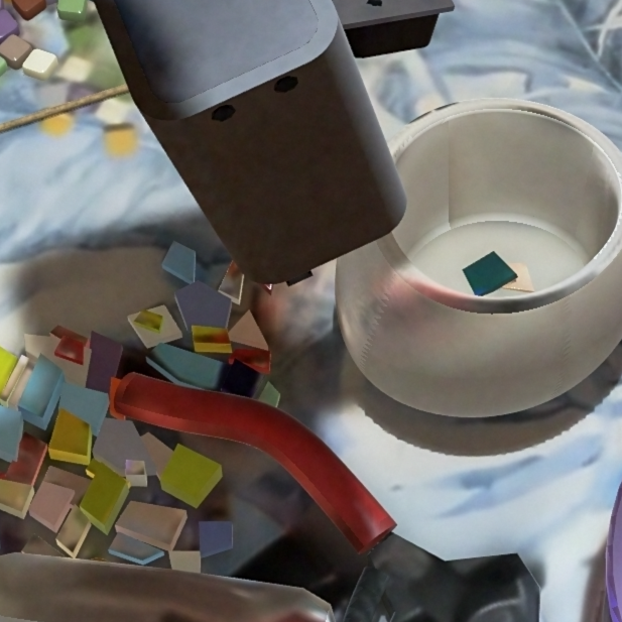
> Depth estimate for the surface at (395, 273), please. Use inches. Number only.
21.3
> depth of the white ceramic cup at (469, 152)
Use inches. Number only.
23.3
> the red handled tile nippers at (454, 601) further than 13 inches from cam
(Y/N)
Y.
> Need depth of the surface at (176, 125) from the camera. Use inches. Number only.
13.7
